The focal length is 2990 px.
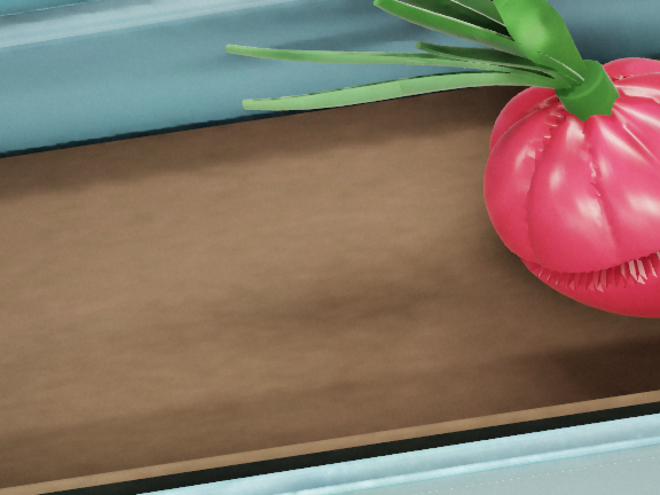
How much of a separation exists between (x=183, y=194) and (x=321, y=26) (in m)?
0.041

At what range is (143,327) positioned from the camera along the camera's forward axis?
53.5 cm

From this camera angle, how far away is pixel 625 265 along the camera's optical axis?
503 millimetres

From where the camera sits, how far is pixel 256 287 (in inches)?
21.12

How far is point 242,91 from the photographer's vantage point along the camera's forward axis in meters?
0.546

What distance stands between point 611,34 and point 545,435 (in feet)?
0.301

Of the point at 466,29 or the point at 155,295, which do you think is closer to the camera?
the point at 466,29

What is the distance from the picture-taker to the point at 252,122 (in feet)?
1.805

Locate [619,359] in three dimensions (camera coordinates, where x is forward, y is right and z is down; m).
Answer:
(0.524, 0.051, 0.020)

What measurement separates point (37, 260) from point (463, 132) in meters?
0.081

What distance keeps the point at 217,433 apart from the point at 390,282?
0.041 meters

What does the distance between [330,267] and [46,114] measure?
0.196ft

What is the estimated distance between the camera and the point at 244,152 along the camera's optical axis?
0.548m

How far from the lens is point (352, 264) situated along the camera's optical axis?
536 mm

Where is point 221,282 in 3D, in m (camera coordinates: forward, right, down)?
(0.537, -0.019, 0.006)

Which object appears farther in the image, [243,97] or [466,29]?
[243,97]

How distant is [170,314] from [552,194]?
7.9cm

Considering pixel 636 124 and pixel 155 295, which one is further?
pixel 155 295

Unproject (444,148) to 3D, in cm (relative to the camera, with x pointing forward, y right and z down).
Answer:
(54.4, 2.1, -1.8)

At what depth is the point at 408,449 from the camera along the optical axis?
1.651 feet

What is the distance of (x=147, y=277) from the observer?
1.769 ft
